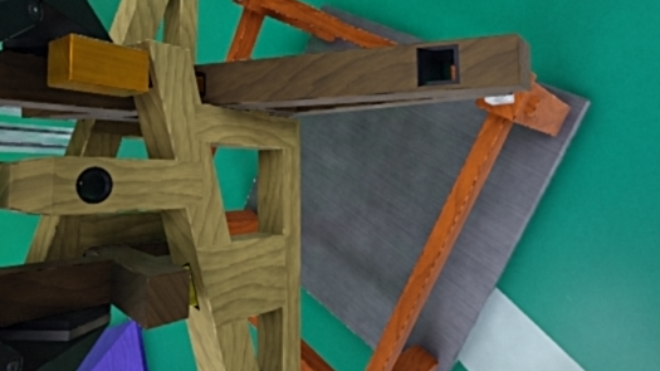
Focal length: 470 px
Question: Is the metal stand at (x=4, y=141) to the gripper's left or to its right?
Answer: Left.

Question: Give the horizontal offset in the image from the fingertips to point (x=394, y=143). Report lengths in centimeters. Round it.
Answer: Right: 11 cm.

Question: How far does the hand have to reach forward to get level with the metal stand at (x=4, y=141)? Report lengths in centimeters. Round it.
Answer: Around 24 cm.

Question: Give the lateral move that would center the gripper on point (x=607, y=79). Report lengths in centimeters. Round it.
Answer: Right: 22 cm.

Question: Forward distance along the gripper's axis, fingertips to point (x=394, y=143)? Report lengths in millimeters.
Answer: Around 133 mm.

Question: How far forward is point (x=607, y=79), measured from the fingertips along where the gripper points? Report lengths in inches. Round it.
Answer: Around 3 in.

